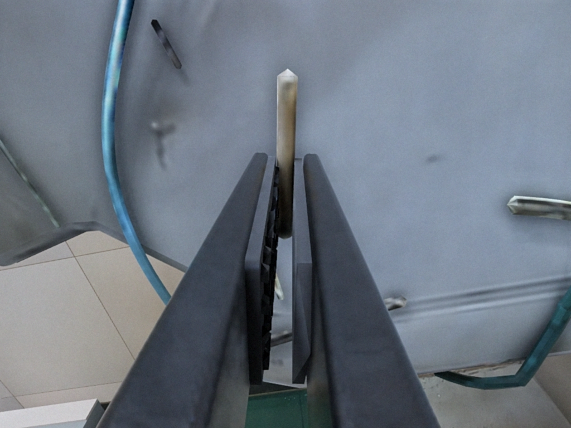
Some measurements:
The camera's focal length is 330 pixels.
Compute the depth of the long blue strip at (x=117, y=58) in camera coordinates. [millimetres] Reply in plain English.
Depth: 103 millimetres.
i need the depth for the teal cable at (x=530, y=369)
[millimetres] Reply in plain English.
About 159 millimetres from the camera.
Tell me how far into the scene point (x=270, y=375) sits, measured from the camera. [millimetres] Reply in plain English.
It's 173 millimetres away.
